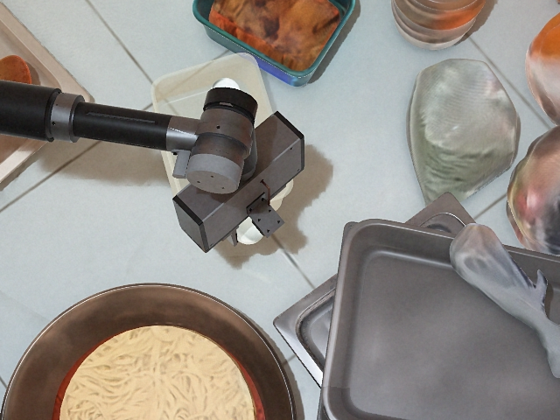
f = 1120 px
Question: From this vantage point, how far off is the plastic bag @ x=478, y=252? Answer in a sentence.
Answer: The plastic bag @ x=478, y=252 is at a depth of 1.37 m.

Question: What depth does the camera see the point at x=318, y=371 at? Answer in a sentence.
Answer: In camera coordinates, the point at x=318, y=371 has a depth of 1.42 m.

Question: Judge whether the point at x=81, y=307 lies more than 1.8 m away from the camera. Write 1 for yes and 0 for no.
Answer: 0

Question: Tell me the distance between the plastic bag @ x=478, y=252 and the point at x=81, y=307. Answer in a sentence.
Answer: The segment joining the plastic bag @ x=478, y=252 and the point at x=81, y=307 has a length of 0.50 m.

